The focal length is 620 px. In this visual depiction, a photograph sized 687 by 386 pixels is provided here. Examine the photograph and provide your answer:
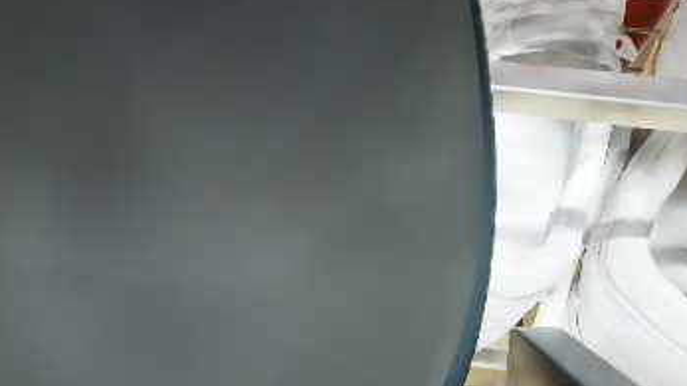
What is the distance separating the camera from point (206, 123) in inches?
3.63

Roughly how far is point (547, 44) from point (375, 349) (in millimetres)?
203

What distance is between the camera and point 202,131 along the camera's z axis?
3.61 inches

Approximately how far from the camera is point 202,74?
3.77 inches

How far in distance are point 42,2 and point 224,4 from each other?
0.029 m

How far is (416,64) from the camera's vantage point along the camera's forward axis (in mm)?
96

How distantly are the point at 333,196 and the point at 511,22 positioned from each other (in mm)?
210

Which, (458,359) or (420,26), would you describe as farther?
(420,26)

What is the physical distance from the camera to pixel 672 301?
0.719 feet

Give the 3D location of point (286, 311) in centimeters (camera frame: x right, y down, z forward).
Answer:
(-0.8, 1.6, 8.1)

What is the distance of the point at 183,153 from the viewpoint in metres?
0.090

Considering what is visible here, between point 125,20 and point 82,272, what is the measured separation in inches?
1.62

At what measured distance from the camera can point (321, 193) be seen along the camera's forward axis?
0.289 feet

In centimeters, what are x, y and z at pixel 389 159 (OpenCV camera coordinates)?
(0.6, -0.5, 9.0)

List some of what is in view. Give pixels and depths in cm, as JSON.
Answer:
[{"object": "metal shoe rack", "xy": [583, 96], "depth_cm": 13.0}]

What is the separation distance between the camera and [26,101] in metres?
0.090
